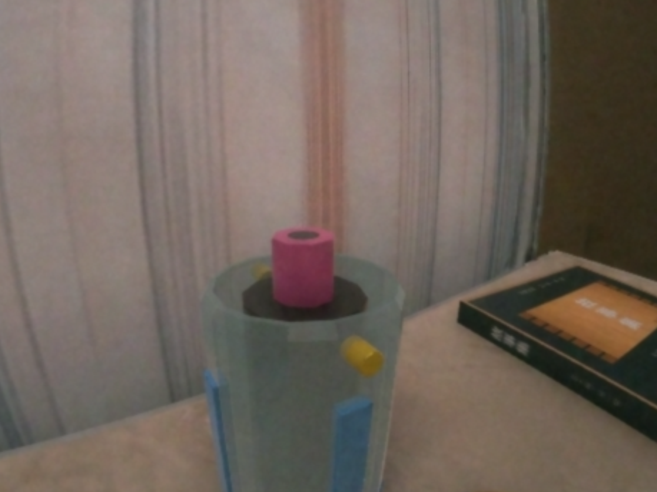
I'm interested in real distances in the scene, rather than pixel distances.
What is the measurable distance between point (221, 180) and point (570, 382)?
21.2 cm

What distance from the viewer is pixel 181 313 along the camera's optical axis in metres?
0.241

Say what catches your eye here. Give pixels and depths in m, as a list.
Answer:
- translucent cylindrical container [272,378]: 0.090 m

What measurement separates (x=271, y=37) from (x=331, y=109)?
62mm

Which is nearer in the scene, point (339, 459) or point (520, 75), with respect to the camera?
point (339, 459)

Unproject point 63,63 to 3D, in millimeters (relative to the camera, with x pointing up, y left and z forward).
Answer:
(89, 124, 169)

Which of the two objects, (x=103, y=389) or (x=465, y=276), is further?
(x=465, y=276)

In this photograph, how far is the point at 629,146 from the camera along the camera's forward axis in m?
1.378

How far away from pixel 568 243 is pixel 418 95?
58.00 inches

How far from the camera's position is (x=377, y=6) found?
0.911 feet

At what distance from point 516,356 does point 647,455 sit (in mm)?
91

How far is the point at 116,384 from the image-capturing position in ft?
0.732

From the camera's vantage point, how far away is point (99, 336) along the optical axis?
212 millimetres

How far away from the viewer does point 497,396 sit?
7.14 inches

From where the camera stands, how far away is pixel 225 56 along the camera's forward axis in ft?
0.725

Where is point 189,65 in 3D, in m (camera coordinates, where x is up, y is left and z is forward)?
(0.097, 0.072, 0.210)

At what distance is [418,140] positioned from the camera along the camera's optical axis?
13.09 inches

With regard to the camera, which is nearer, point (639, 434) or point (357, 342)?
point (357, 342)
